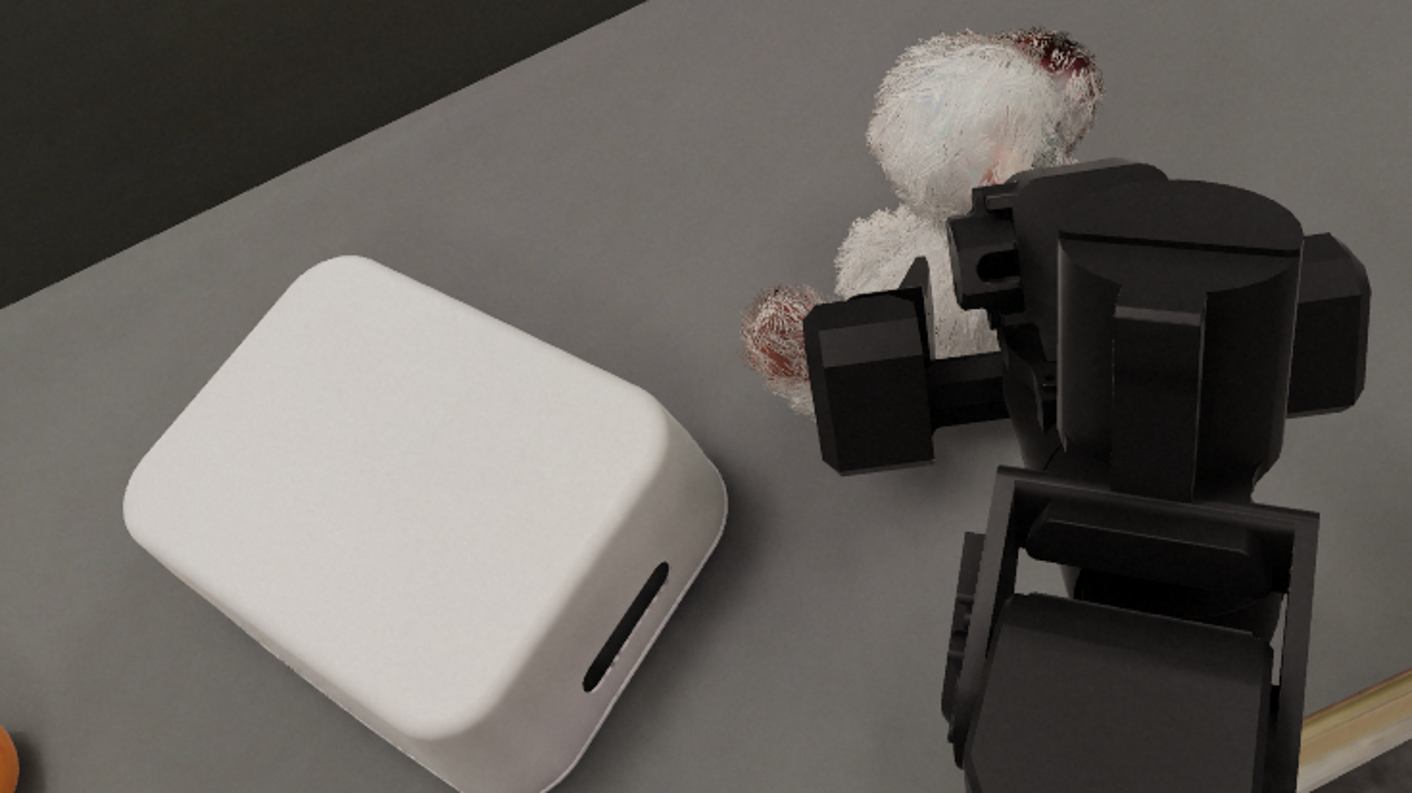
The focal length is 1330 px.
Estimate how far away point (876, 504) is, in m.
0.680
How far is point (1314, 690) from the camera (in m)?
0.573
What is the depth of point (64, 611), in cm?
78.8
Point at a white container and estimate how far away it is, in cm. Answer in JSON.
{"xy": [433, 429], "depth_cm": 67.1}
